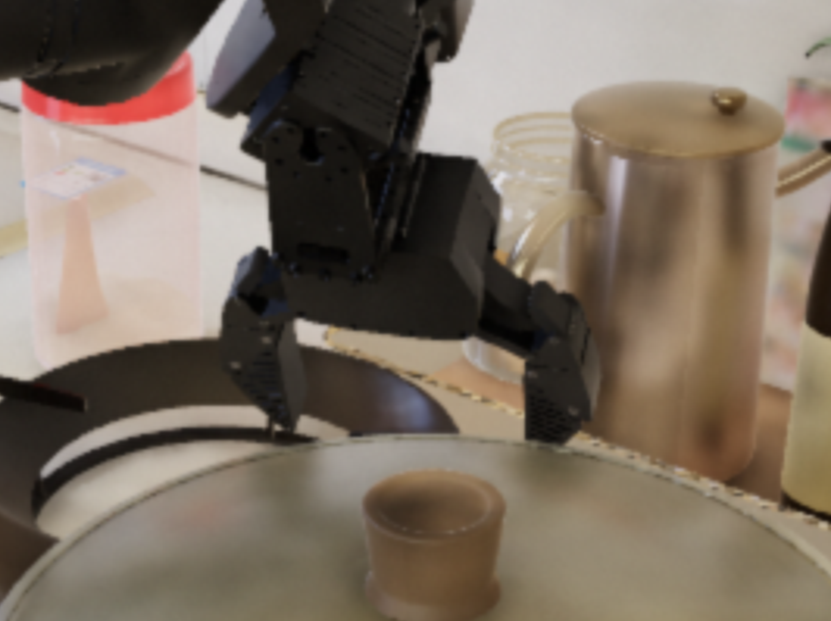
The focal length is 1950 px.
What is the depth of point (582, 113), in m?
0.960
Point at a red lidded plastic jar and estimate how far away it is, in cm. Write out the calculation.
Position in the image: (142, 204)
Opposite edges: (28, 238), (199, 232)
Span in pixels = √((199 − 28)² + (238 − 232)²) = 171 px
Actual span ≈ 9.6 cm
Distance from the camera = focal length × actual span ÷ span in pixels = 1950 × 9.6 ÷ 171 = 109.5 cm
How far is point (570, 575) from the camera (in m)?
0.689
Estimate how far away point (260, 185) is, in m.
1.383
